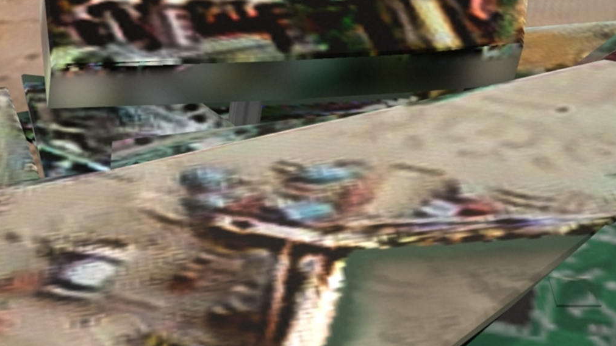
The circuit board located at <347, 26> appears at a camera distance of 21.2 inches.
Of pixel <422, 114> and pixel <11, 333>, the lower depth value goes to pixel <11, 333>.
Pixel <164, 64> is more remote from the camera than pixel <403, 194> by 4.4 inches.
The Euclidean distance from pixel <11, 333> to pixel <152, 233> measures 1.7 inches.
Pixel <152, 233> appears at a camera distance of 15.7 inches.
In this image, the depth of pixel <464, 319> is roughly 13.9 inches.
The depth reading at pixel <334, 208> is 15.8 inches.
